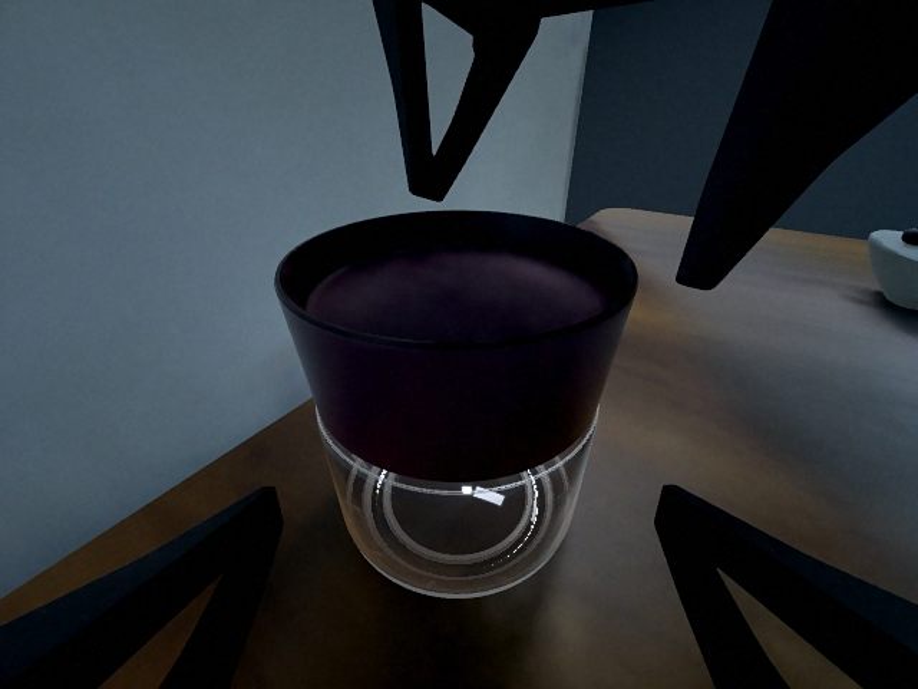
Q1. Along the gripper's axis, how far is the point at (633, 267) ahead of the jaws? I need it in inches. Number only.
A1. 0.7

Q2. Along the gripper's axis, how far is the point at (861, 547) ahead of the jaws? I need it in inches. Number only.
A2. 0.9

Q3. Along the gripper's axis, how far is the point at (162, 520) ahead of the jaws? I need it in inches. Number only.
A3. 1.4

Q4. Find the left/right offset of the point at (162, 520) relative to the tips of the gripper. I need it in inches. Number only. Positive means right.
A4. -4.6

Q5. Is the point at (861, 547) sitting left or right of the fingertips?
A5. right

Q6. Identify whether the point at (633, 267) is left or right of the gripper in the image.
A6. right

